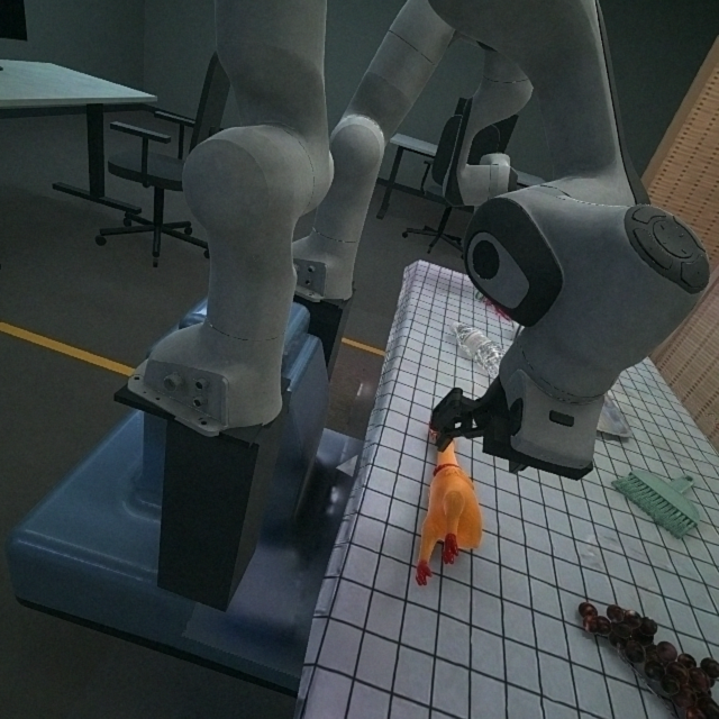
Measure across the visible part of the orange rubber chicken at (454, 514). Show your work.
Actual size ≈ 6.5 cm
Opposite edges: (428, 511), (481, 518)
Size in pixels = sqrt((481 - 428)^2 + (518 - 511)^2) = 53 px
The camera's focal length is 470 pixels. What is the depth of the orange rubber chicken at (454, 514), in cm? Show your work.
Depth = focal length * actual size / size in pixels = 470 * 6.5 / 53 = 57.6 cm
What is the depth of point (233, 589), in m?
0.880
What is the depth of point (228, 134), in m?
0.449
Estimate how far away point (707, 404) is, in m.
1.282
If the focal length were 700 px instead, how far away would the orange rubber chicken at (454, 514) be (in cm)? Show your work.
Depth = focal length * actual size / size in pixels = 700 * 6.5 / 53 = 85.8 cm
